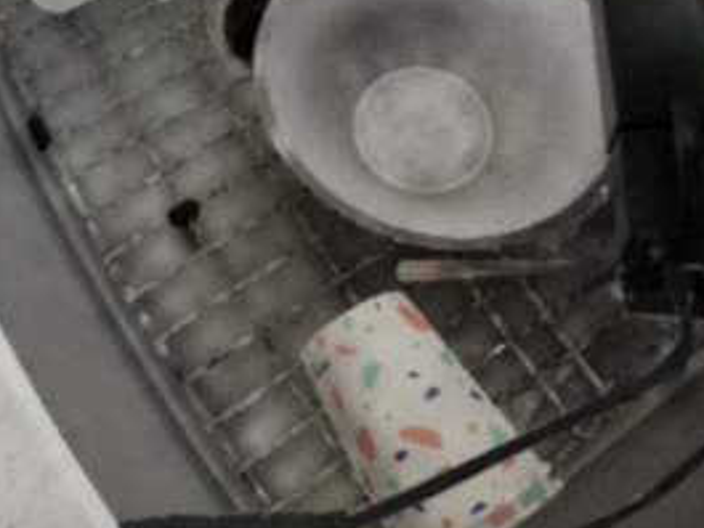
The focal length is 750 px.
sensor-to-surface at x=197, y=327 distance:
0.418 metres
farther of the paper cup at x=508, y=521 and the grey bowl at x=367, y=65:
The grey bowl
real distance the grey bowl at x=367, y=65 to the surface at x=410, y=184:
0.079 metres
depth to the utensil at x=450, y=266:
0.412 metres
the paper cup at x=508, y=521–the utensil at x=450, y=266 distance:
0.158 metres
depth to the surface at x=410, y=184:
0.426 metres
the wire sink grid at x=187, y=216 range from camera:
0.411 metres
